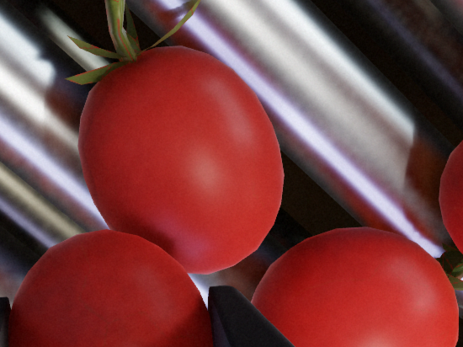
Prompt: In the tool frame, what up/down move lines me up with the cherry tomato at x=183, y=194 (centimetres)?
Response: up: 1.1

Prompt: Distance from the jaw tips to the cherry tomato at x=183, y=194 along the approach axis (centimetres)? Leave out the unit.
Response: 1.2

